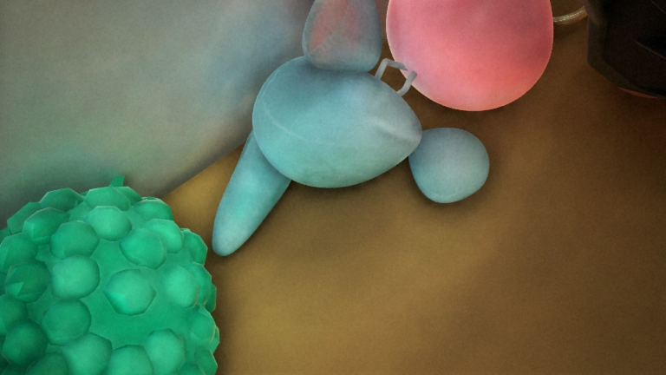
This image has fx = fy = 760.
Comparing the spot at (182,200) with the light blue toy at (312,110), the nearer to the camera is the light blue toy at (312,110).
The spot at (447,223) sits 18 cm from the camera.
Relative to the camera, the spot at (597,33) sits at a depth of 15 cm.
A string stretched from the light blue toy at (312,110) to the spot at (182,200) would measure 5 cm.
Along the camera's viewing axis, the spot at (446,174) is 18 cm out.
